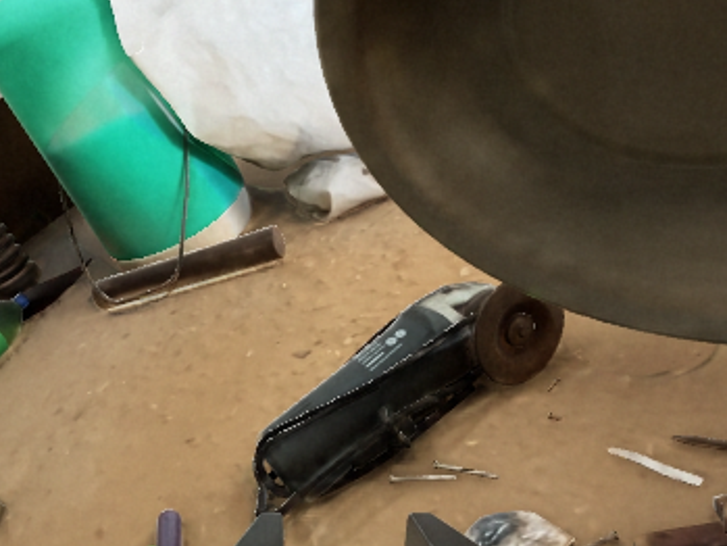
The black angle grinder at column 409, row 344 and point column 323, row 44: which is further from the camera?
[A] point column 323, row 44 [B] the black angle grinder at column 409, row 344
[B]
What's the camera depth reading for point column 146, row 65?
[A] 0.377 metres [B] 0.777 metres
[B]
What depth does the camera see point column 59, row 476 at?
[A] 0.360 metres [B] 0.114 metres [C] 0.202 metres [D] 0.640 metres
[D]
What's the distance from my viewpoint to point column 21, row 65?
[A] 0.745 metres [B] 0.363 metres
[A]
